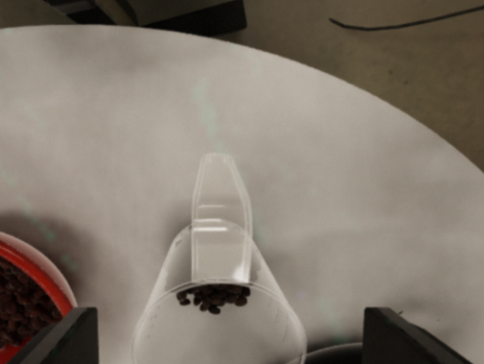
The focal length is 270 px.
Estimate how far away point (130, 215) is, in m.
0.198
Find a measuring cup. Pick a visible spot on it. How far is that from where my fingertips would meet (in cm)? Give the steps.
Where the fingertips would meet: at (227, 317), depth: about 10.0 cm
Measuring cup: at (192, 362), depth: about 15.8 cm
Forward = object depth - fingertip depth = 15.8 - 10.0 = 5.8 cm
Right of the fingertips: about -1.6 cm
Down from the fingertips: about 5.3 cm
Straight-line distance = sqrt(forward^2 + right^2 + down^2) = sqrt(5.8^2 + (-1.6)^2 + 5.3^2) = 8.0 cm
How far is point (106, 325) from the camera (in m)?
0.227
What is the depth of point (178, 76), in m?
0.170
